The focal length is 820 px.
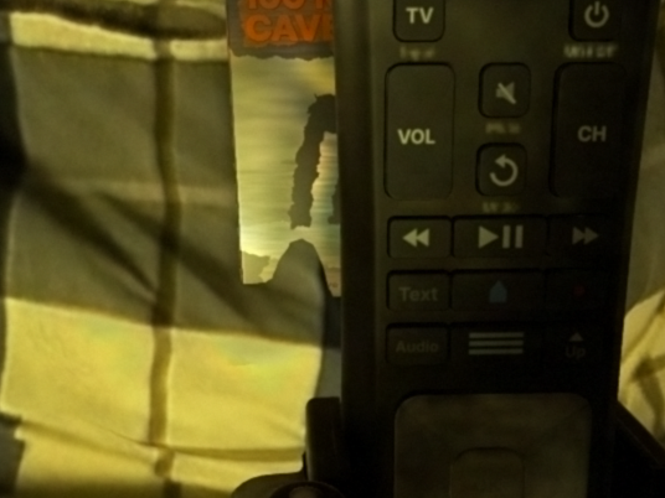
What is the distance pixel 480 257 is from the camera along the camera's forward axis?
129 mm

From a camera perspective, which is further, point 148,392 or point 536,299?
point 148,392

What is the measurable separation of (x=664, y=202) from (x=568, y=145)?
0.350m

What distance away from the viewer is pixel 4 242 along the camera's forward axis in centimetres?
39.5

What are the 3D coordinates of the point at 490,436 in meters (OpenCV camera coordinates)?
(0.027, 0.032, 0.138)

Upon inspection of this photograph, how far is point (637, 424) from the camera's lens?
146 mm

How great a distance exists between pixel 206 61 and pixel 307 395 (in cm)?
17.9

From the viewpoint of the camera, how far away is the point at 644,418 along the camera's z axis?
466 mm

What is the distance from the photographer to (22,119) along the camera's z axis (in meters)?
0.420

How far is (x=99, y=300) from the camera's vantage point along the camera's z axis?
397mm

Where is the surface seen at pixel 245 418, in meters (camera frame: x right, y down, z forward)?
(-0.046, 0.089, 0.430)

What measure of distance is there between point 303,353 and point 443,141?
29.2 centimetres

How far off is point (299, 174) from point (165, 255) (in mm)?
80

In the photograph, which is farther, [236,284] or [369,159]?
[236,284]

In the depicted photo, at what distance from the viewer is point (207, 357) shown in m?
0.398

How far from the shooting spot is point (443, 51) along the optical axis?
0.124 m
